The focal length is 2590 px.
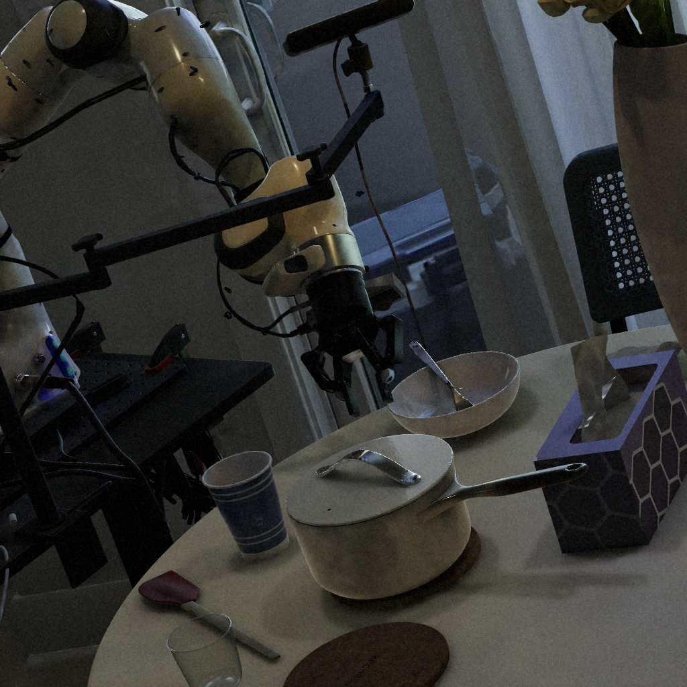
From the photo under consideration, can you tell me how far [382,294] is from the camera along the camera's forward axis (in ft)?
11.09

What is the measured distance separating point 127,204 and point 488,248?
642 millimetres

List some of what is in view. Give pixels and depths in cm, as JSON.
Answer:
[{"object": "saucepan", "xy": [416, 531], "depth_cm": 291.2}, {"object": "chair", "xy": [594, 234], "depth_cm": 384.8}, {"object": "cookware", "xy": [358, 475], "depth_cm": 299.7}, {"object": "clear glass", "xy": [219, 663], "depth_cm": 287.0}]

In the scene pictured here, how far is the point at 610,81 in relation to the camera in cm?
395.0

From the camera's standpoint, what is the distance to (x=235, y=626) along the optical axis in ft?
9.91

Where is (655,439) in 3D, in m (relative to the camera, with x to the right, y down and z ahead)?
(0.355, 0.109, 2.954)

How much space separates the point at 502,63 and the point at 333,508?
1.25 m

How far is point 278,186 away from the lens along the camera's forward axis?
336.0 cm

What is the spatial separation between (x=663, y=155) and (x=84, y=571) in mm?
978

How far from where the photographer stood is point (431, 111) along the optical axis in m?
4.12

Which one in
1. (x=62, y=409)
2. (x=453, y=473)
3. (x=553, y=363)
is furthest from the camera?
(x=62, y=409)

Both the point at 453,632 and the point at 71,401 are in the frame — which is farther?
the point at 71,401

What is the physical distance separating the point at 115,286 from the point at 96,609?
660mm

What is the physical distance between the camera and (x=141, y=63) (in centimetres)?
349.7

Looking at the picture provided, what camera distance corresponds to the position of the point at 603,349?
9.725 feet

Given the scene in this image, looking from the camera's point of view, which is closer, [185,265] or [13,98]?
[13,98]

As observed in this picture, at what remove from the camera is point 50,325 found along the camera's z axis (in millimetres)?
3787

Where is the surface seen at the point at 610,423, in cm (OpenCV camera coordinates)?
(30.8, 9.2, 299.5)
